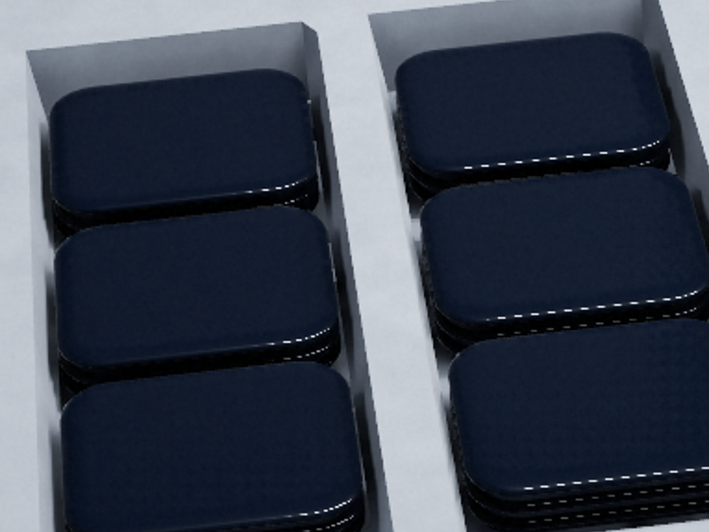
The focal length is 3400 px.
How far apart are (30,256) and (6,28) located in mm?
69

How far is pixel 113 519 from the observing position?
523 mm

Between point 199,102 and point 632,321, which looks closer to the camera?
point 632,321

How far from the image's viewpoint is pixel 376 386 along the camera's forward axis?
0.54 meters

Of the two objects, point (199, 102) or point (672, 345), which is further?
point (199, 102)

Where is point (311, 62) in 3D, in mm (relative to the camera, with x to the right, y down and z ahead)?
(-8, -37, 621)

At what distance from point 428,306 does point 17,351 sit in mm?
72

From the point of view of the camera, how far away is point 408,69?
613 millimetres

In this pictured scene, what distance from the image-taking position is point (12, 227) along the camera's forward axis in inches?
22.68

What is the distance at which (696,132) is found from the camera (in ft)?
1.92

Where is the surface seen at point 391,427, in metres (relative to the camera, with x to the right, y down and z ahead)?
(0.006, 0.025, 0.529)

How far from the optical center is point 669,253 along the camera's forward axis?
566 mm

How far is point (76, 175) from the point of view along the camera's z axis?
59.4 centimetres

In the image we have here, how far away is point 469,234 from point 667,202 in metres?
0.03

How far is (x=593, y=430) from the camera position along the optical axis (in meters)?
0.53

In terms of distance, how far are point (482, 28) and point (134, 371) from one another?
0.11 meters

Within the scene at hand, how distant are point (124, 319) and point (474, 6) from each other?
0.332 feet

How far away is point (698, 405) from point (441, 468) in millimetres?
44

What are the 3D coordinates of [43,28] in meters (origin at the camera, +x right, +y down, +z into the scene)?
(-0.057, -0.043, 0.623)

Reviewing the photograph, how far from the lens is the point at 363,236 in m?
0.57
